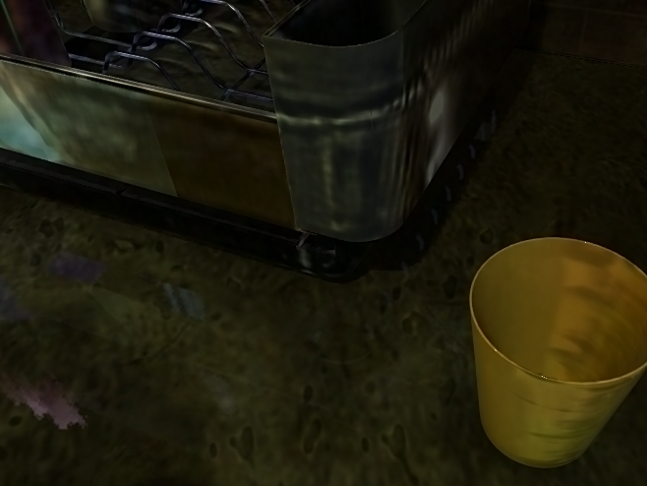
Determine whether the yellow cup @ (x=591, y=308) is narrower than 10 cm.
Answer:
Yes
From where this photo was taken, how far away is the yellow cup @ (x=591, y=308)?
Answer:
Approximately 29.5 cm
